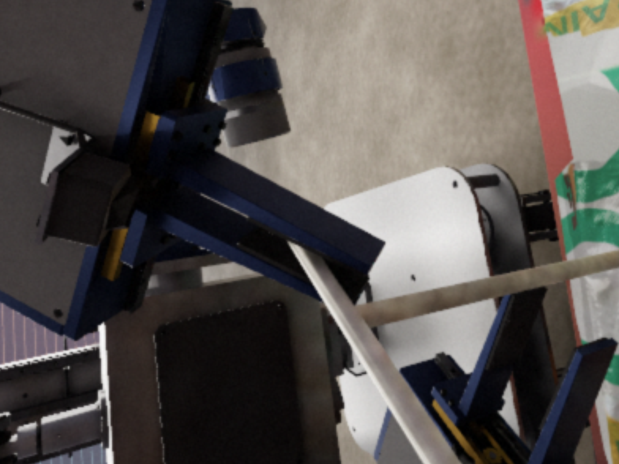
What's the camera's distance to the spot at pixel (43,414) (centimeters)? Answer in JSON.

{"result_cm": 87.9}

Which is the far one, the spot at pixel (78,275) or the spot at pixel (125,333)? Answer in JSON.

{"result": "spot at pixel (125,333)"}

What depth would a depth sensor at the camera report for the spot at pixel (97,14) (centimeters)? Answer in JSON.

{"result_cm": 18.7}

